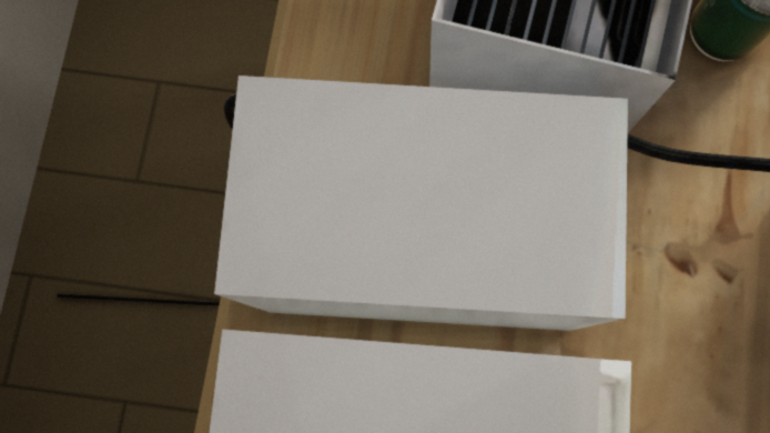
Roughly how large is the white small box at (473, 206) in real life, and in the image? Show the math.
Physical size: about 16.5 cm
Opposite edges: (225, 192), (626, 216)
Apparent size = sqrt((626 - 225)^2 + (216 - 192)^2) = 402 px
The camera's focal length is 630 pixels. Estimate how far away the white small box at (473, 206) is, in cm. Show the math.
Depth = focal length * physical size / apparent size = 630 * 16.5 / 402 = 25.9 cm
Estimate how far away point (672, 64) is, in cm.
27.9
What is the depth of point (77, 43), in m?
1.254
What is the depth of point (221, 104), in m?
1.236
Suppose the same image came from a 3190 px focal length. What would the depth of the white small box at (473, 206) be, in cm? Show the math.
Depth = focal length * physical size / apparent size = 3190 * 16.5 / 402 = 130.9 cm
